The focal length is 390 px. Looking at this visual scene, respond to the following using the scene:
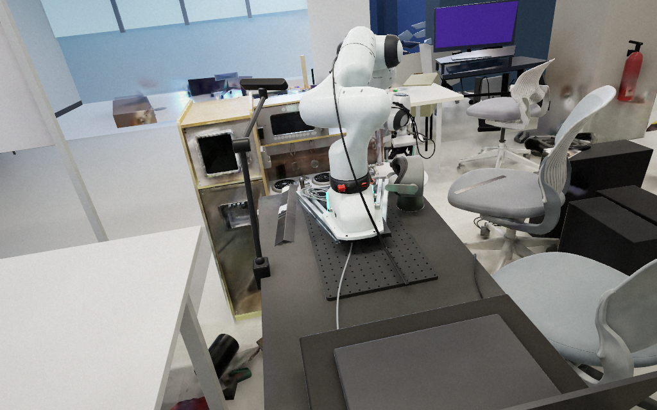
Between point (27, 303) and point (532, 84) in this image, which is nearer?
point (27, 303)

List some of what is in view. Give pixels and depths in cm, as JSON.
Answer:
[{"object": "chair", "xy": [544, 196], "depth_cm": 157.7}, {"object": "headset", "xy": [413, 164], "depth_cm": 126.6}]

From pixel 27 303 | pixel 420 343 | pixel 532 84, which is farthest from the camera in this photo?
pixel 532 84

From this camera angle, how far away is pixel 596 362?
104.3 cm

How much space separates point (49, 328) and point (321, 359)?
0.67m

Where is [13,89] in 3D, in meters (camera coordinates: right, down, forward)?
(-1.198, -0.441, 1.473)

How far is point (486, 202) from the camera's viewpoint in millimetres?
1768

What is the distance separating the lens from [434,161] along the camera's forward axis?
347.2 centimetres

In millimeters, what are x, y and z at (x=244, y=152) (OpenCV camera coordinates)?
(-222, -138, 1020)

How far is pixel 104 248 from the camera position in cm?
121.8

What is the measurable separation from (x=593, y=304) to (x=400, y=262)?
0.63 meters

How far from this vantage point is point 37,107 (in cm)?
151.5

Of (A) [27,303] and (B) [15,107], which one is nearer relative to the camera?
(A) [27,303]

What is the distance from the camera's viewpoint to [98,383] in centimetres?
75.3

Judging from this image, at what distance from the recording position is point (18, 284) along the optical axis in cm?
108.6

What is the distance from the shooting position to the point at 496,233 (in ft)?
6.97

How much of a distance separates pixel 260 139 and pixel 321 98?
0.77 metres

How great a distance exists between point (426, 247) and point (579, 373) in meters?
0.54
